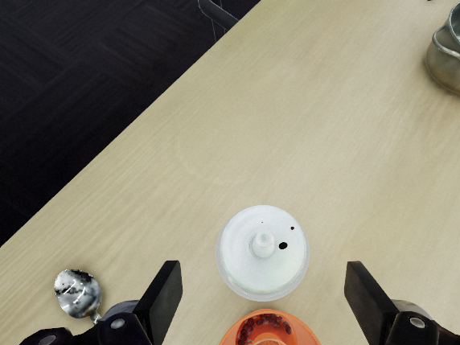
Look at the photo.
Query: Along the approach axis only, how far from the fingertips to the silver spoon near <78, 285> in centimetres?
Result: around 8.5 cm
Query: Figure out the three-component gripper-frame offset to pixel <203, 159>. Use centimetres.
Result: left: 6.9 cm, up: 3.5 cm, forward: 17.1 cm
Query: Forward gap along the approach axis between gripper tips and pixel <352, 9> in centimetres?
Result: around 32.4 cm
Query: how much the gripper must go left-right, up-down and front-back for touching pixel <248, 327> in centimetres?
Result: left: 1.1 cm, down: 10.7 cm, forward: 6.1 cm
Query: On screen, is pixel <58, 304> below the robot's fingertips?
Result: yes
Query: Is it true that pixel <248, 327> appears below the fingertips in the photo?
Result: yes
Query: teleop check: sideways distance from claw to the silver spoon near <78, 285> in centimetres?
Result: left: 18.3 cm
